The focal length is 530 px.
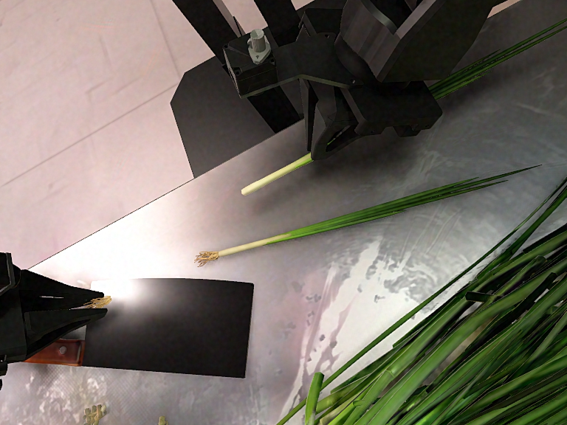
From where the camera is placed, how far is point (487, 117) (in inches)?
18.71

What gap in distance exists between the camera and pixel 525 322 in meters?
0.36

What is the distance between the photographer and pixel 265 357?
0.48 m

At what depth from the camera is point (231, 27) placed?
0.80 m

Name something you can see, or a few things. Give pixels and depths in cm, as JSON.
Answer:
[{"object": "green onion", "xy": [448, 83], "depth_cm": 42.0}, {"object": "cleaver", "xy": [209, 338], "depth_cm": 49.6}]

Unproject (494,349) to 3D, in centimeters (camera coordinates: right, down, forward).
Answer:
(13.9, 9.0, 35.2)

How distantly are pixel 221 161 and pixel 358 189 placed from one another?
2.519ft

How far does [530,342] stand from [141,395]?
1.129 feet

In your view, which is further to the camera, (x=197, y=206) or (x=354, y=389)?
(x=197, y=206)

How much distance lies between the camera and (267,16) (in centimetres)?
80.2

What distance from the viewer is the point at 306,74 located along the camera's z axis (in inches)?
12.69

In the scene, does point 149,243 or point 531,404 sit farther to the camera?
point 149,243

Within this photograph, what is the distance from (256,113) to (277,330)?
32.55 inches

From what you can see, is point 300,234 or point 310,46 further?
point 300,234

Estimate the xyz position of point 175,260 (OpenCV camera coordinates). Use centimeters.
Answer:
(-10.9, 4.9, 53.7)

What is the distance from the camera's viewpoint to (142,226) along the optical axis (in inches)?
22.14

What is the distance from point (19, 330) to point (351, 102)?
0.31 m

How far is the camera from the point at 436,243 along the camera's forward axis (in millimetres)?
457
